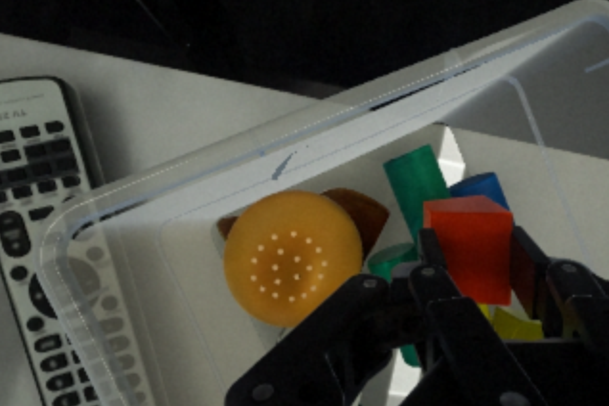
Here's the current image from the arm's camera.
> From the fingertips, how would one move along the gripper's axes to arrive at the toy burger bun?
7.6cm to the left, then 1.2cm down, then 2.0cm forward
